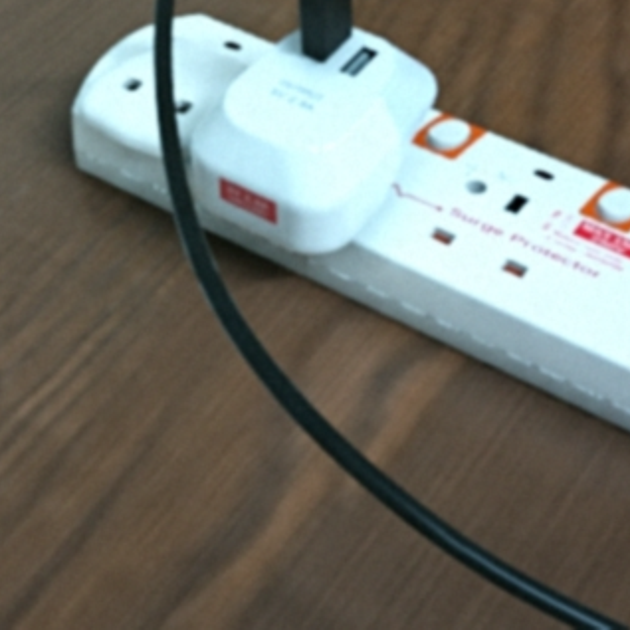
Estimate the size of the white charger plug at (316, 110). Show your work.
Actual size ≈ 6.6 cm
Endpoints: (254, 233), (358, 29)
Size in the image = √((358 − 254)² + (233 − 29)²) = 229 px
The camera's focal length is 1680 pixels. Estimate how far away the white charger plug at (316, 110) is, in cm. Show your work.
Distance from the camera = focal length × actual size / size in the image = 1680 × 6.6 / 229 = 48.4 cm
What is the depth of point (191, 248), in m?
0.323
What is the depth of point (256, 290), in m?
0.485
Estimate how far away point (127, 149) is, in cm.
50.2
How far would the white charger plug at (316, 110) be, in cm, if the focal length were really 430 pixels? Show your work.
Distance from the camera = focal length × actual size / size in the image = 430 × 6.6 / 229 = 12.4 cm
